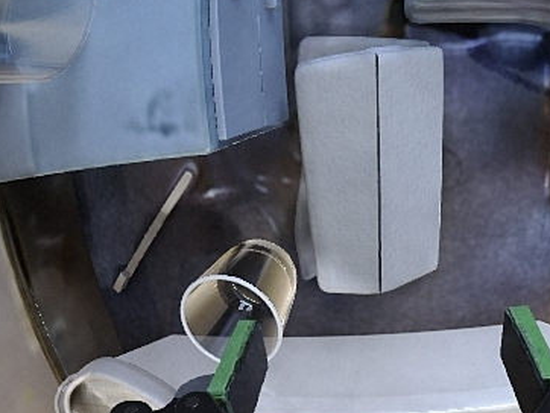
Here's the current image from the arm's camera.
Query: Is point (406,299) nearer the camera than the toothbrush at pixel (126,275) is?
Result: yep
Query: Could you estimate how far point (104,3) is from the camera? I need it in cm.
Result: 17.7 centimeters
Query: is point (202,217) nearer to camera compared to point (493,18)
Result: nope
